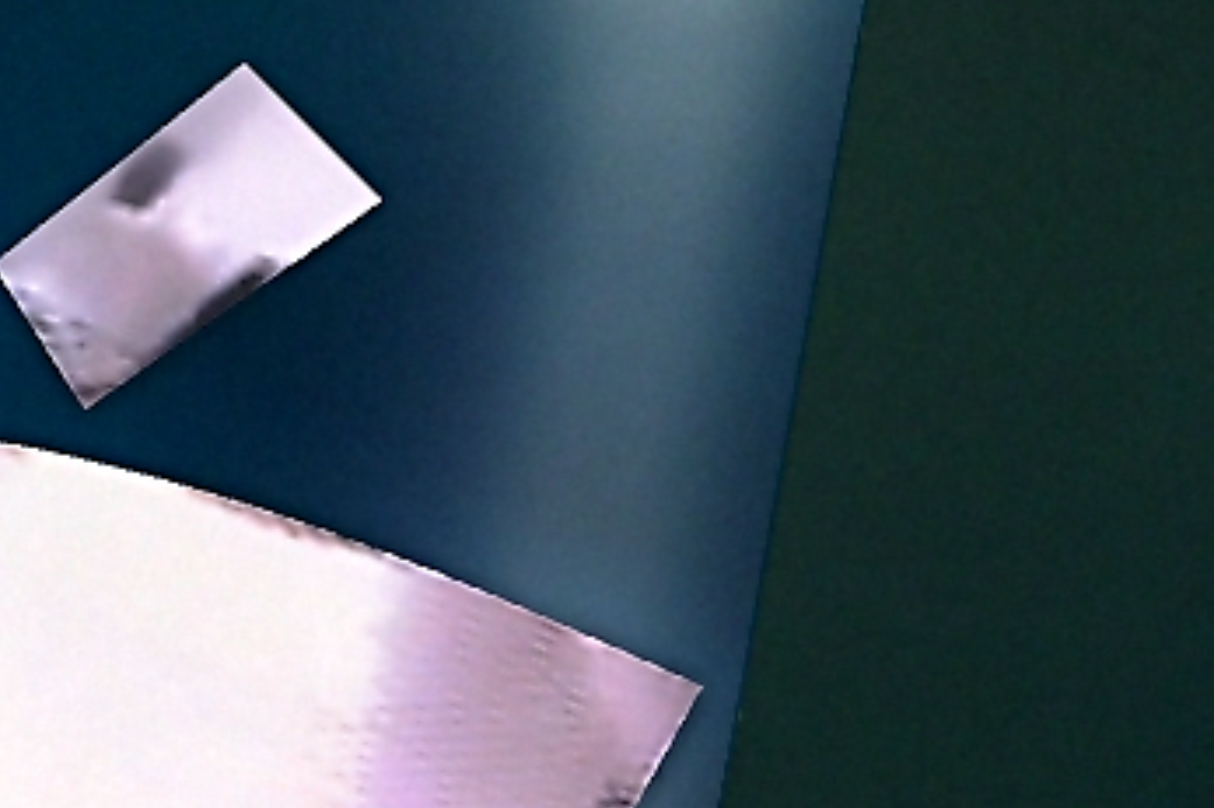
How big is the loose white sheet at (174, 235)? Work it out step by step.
True size ~ 14.2 cm
Edge pixels: (39, 337), (311, 133)
Size in the image = sqrt((311 - 39)**2 + (337 - 133)**2) = 340 px
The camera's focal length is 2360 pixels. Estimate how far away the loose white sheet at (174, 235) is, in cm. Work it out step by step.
Depth = focal length * true size / size in the image = 2360 * 14.2 / 340 = 98.6 cm
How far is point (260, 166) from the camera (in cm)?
95.0
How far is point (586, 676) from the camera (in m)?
0.89
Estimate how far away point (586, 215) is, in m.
0.96
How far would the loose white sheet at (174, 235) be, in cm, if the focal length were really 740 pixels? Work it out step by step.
Depth = focal length * true size / size in the image = 740 * 14.2 / 340 = 30.9 cm
